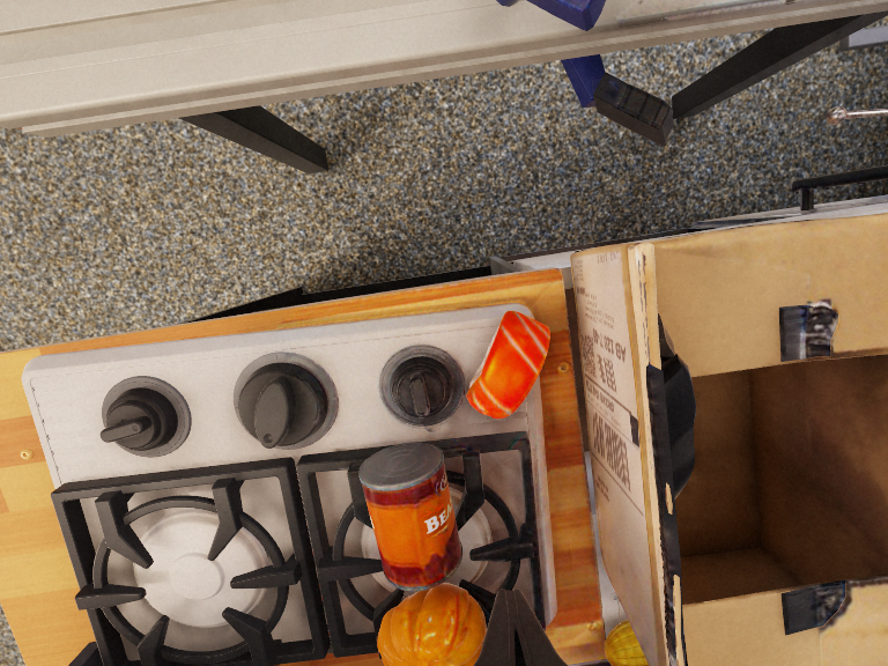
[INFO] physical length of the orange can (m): 0.076
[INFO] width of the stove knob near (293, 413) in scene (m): 0.049
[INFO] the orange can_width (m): 0.043
